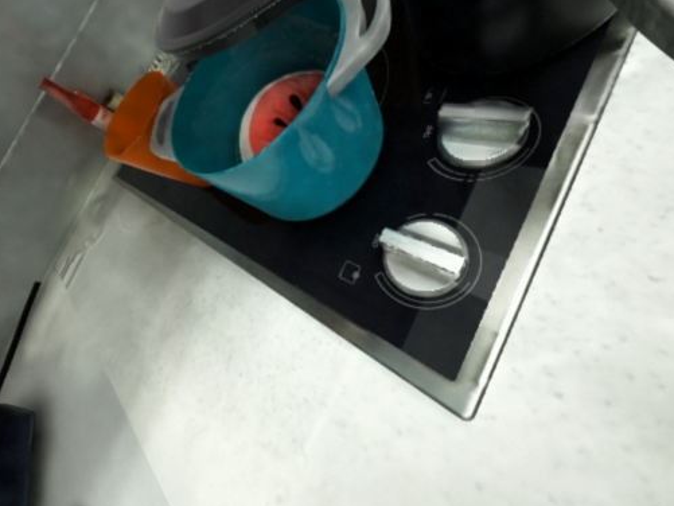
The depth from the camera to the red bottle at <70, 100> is 268 mm.
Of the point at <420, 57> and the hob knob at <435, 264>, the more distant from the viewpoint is the point at <420, 57>.
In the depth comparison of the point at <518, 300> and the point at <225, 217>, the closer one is the point at <518, 300>.
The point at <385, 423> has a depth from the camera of 141 mm.
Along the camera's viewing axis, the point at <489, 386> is 128 mm out.
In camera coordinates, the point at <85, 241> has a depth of 340 mm.
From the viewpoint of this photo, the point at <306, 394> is 160 mm away.
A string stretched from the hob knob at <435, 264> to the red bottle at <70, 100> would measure 445 mm.
